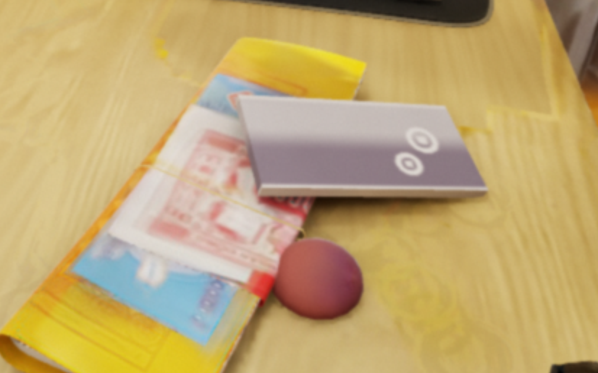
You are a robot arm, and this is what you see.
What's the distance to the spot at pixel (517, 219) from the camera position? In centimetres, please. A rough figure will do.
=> 36 cm.
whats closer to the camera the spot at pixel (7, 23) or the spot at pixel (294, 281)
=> The spot at pixel (294, 281).
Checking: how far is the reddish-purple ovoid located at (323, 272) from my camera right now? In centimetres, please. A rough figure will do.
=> 31 cm.
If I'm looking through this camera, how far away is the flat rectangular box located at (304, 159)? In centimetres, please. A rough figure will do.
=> 34 cm.
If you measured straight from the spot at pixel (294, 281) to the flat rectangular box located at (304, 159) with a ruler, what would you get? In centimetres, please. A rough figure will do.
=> 6 cm.
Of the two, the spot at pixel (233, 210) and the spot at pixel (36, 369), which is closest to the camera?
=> The spot at pixel (36, 369).
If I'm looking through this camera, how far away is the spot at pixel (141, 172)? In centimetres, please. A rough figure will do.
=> 34 cm.
